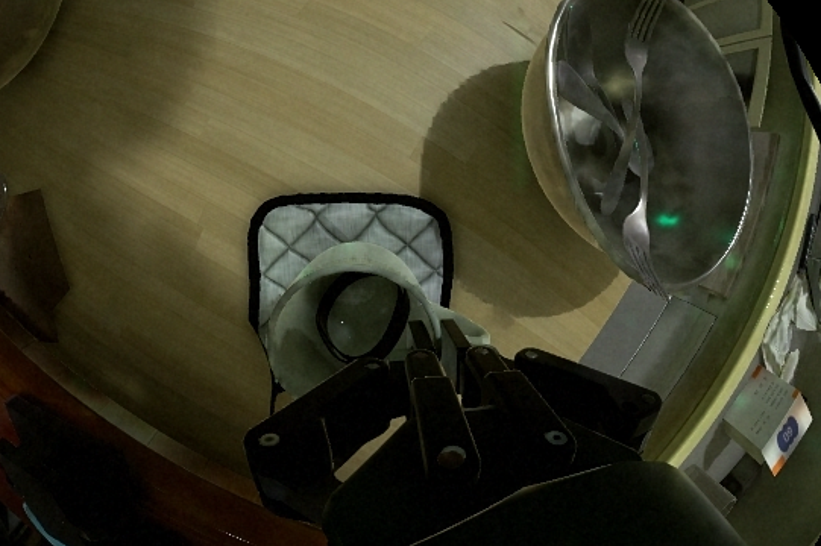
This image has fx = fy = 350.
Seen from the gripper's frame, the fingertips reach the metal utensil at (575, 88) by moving 8.6 centimetres right, 14.0 centimetres up and 1.7 centimetres forward.
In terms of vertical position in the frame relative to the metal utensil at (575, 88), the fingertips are further down.
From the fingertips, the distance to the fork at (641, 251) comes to 15.8 centimetres.
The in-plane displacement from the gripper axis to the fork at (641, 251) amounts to 15.0 centimetres right and 4.7 centimetres up.
